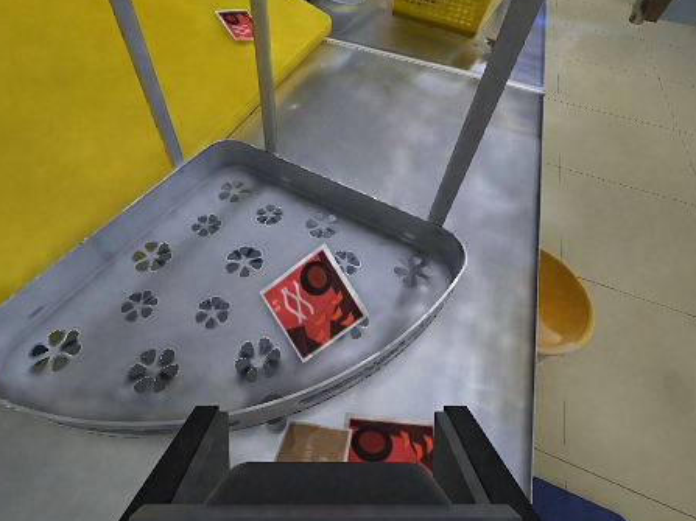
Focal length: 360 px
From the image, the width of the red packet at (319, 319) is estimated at 57 mm.
